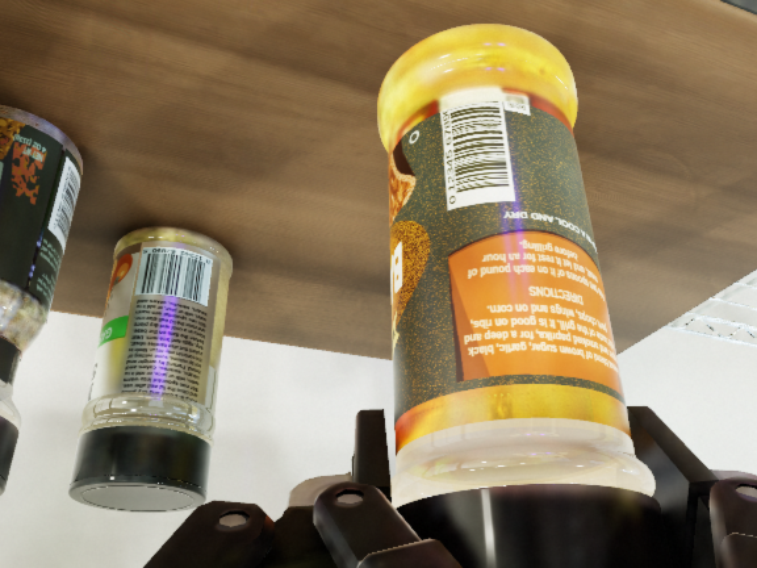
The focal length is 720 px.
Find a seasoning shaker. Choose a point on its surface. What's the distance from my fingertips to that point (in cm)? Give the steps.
Where the fingertips would meet: at (499, 443), depth ≈ 16.8 cm
Seasoning shaker: at (166, 334), depth ≈ 30.1 cm
Ahead = object depth − fingertip depth = 30.1 − 16.8 = 13.3 cm
Right of the fingertips ≈ -12.0 cm
Down from the fingertips ≈ -1.6 cm
Distance = √(ahead² + right² + down²) = √(13.3² + (-12.0)² + (-1.6)²) = 18.0 cm
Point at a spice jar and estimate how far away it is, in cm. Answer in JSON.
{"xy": [501, 120], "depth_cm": 16.5}
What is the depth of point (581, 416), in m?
0.132
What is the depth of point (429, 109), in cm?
17.4
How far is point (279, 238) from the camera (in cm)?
33.9
